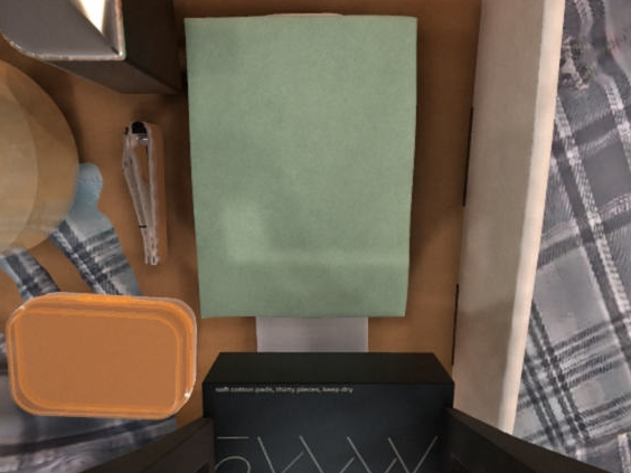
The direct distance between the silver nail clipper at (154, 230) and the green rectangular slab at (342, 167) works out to 7 cm.
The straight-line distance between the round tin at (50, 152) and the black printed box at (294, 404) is 11 cm.
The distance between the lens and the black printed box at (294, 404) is 10 cm.
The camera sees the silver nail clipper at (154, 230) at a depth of 14 cm.
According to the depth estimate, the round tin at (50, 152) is 13 cm from the camera.
